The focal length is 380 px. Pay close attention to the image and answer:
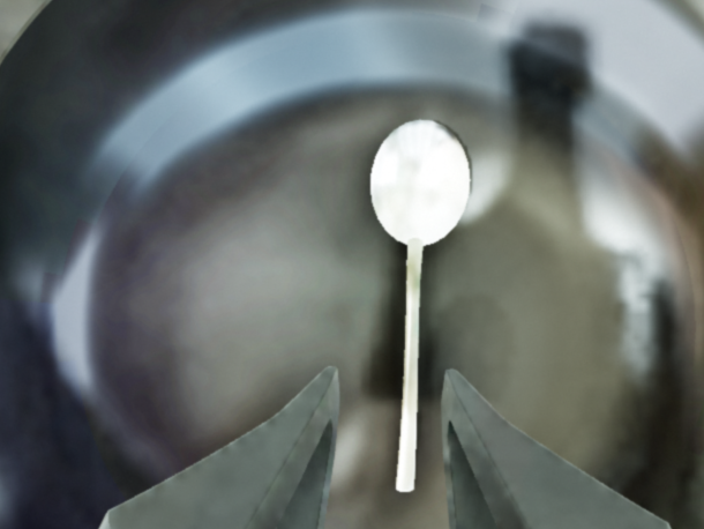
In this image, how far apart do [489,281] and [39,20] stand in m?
0.181

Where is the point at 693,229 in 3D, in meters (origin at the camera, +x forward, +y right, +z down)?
(0.104, 0.129, -0.012)

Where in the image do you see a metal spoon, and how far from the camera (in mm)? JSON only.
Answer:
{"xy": [424, 191], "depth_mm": 143}

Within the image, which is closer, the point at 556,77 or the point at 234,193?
the point at 556,77

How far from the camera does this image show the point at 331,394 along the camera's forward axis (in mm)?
94

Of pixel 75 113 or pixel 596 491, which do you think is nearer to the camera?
pixel 596 491

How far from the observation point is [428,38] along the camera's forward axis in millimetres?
115

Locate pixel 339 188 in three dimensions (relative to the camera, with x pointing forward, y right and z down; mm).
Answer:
(146, -5, -29)

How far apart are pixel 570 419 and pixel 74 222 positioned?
214mm

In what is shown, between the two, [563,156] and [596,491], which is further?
[563,156]

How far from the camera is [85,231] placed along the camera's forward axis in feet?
0.389

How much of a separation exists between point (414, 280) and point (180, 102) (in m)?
0.108

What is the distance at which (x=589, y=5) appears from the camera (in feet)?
0.278

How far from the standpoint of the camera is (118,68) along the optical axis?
0.096m

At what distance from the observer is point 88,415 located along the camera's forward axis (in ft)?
0.400

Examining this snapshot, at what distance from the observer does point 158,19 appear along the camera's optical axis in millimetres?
92

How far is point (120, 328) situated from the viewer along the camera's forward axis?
0.439ft

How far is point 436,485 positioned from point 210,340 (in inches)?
4.59
